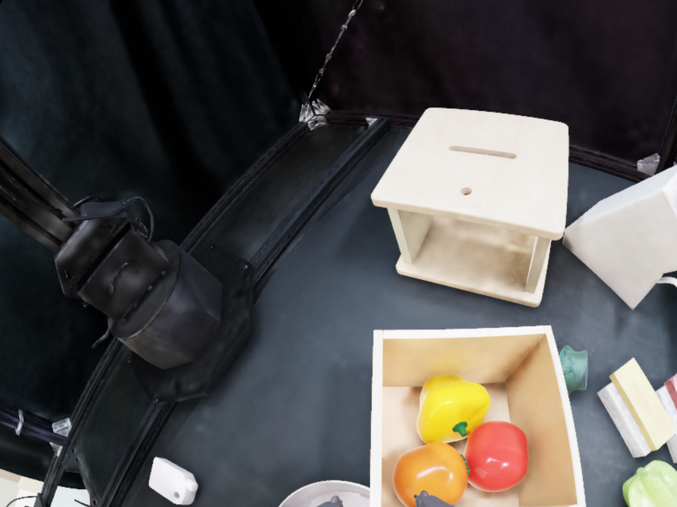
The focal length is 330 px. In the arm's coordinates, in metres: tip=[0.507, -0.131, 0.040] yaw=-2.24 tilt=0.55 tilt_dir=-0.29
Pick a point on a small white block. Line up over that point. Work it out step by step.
Small white block: pixel (170, 485)
Where the gripper would land: (381, 501)
Error right in the image: about -0.244 m
Error up in the image: about -0.031 m (measured parallel to the ground, though from here the point appears above the landing spot)
Image right, in the arm's axes = (cos(yaw), sin(yaw)) = (cos(-2.24), sin(-2.24)) = (-0.620, -0.784)
Image up, in the arm's axes = (-sin(yaw), cos(yaw)) = (0.784, -0.620)
Move = error right * image right + error up * image up = -0.244 * (-0.620, -0.784) + (-0.031) * (0.784, -0.620) = (0.127, 0.211) m
Target = tip + move = (0.507, -0.131) + (0.127, 0.211) = (0.634, 0.080) m
Length of the move = sqrt(0.127^2 + 0.211^2) = 0.246 m
Already lined up (within 0.02 m)? 0.246 >= 0.02, so no
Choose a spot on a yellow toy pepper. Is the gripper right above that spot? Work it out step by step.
Yellow toy pepper: pixel (455, 412)
Where the gripper would land: (381, 501)
Error right in the image: about 0.037 m
Error up in the image: about 0.053 m
Image right, in the arm's axes = (cos(yaw), sin(yaw)) = (cos(-2.24), sin(-2.24)) = (-0.620, -0.784)
Image up, in the arm's axes = (-sin(yaw), cos(yaw)) = (0.784, -0.620)
Move = error right * image right + error up * image up = 0.037 * (-0.620, -0.784) + 0.053 * (0.784, -0.620) = (0.019, -0.062) m
Target = tip + move = (0.507, -0.131) + (0.019, -0.062) = (0.526, -0.193) m
Length of the move = sqrt(0.019^2 + (-0.062)^2) = 0.065 m
Lined up (within 0.02 m)? 0.065 >= 0.02, so no
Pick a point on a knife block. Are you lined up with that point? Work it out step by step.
Knife block: pixel (651, 222)
Where the gripper would land: (381, 501)
Error right in the image: about 0.208 m
Error up in the image: about 0.156 m
Image right, in the arm's axes = (cos(yaw), sin(yaw)) = (cos(-2.24), sin(-2.24)) = (-0.620, -0.784)
Image up, in the arm's axes = (-sin(yaw), cos(yaw)) = (0.784, -0.620)
Move = error right * image right + error up * image up = 0.208 * (-0.620, -0.784) + 0.156 * (0.784, -0.620) = (-0.007, -0.260) m
Target = tip + move = (0.507, -0.131) + (-0.007, -0.260) = (0.500, -0.391) m
Length of the move = sqrt((-0.007)^2 + (-0.260)^2) = 0.260 m
Lined up (within 0.02 m)? 0.260 >= 0.02, so no
